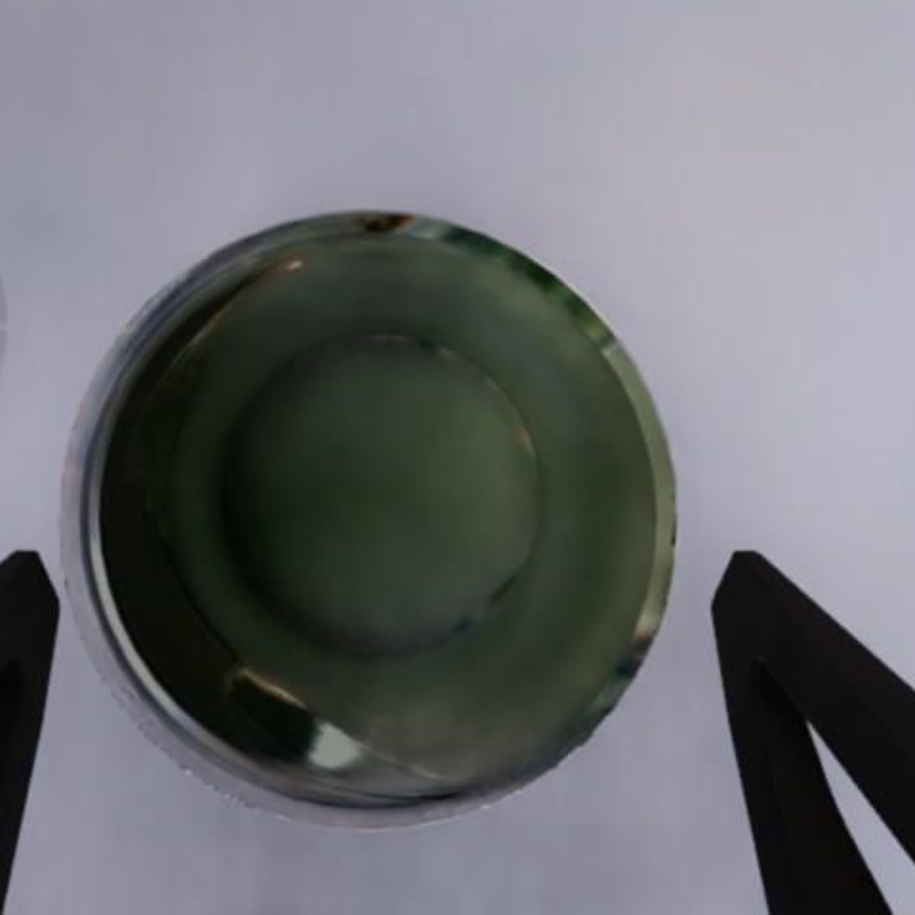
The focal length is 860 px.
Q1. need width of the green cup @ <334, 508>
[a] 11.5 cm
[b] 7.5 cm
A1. [b]

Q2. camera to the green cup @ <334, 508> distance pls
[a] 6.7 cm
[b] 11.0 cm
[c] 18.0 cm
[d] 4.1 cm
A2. [c]

